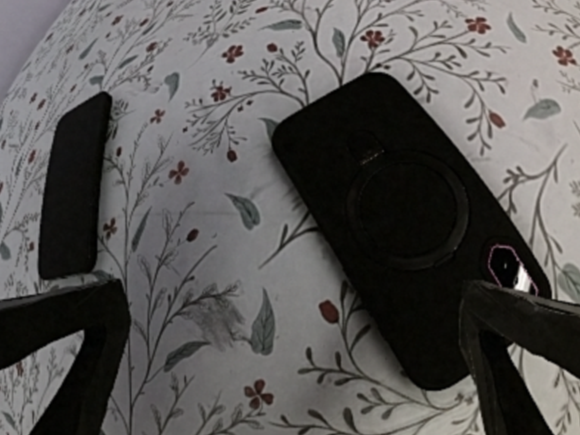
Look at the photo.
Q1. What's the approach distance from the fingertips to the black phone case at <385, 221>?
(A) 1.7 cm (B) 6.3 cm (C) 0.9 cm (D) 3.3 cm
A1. B

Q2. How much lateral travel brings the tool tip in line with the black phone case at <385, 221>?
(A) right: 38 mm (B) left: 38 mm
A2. A

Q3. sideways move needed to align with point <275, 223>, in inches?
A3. left: 0.5 in

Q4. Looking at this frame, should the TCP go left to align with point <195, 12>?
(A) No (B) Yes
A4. B

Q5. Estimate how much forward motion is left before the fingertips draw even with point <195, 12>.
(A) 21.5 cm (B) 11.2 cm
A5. A

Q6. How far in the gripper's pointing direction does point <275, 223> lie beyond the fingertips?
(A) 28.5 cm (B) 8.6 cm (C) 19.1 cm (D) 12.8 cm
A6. B

